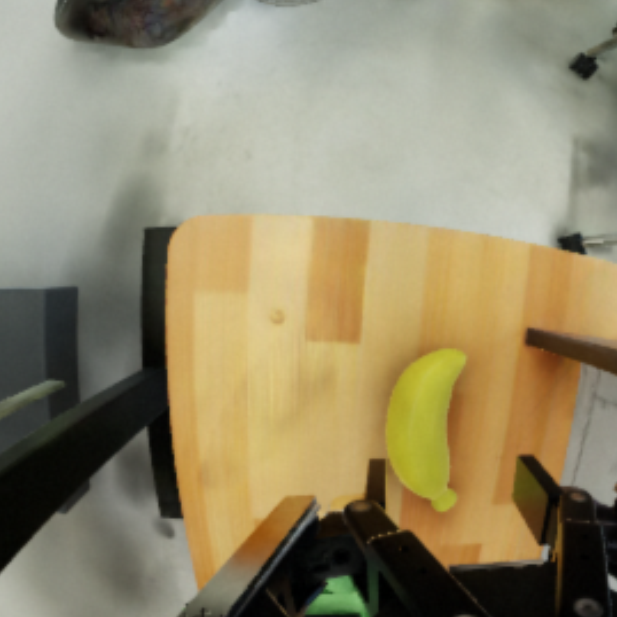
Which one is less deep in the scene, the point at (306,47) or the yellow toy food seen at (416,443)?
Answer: From the camera's viewpoint, the closer of the point at (306,47) and the yellow toy food seen at (416,443) is the yellow toy food seen at (416,443).
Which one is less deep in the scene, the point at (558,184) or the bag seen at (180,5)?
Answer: From the camera's viewpoint, the closer of the point at (558,184) and the bag seen at (180,5) is the bag seen at (180,5).
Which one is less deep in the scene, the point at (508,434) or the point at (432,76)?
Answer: From the camera's viewpoint, the closer of the point at (508,434) and the point at (432,76) is the point at (508,434).
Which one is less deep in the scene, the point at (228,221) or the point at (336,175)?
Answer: From the camera's viewpoint, the closer of the point at (228,221) and the point at (336,175) is the point at (228,221).
